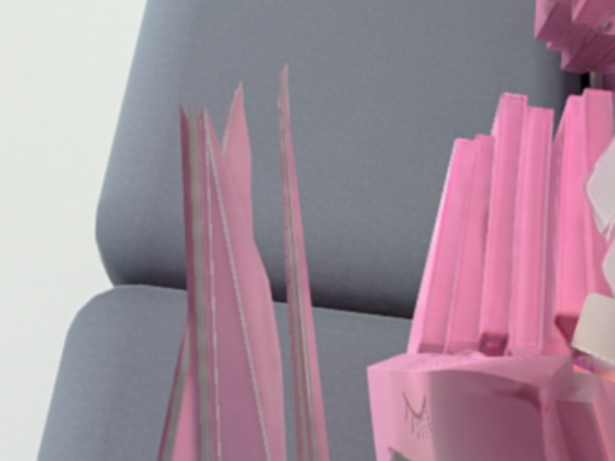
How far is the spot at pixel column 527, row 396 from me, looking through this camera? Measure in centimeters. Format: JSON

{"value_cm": 32.2}

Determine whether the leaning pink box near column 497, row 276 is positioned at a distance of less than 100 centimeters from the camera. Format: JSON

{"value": true}

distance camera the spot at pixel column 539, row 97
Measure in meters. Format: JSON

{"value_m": 1.045}

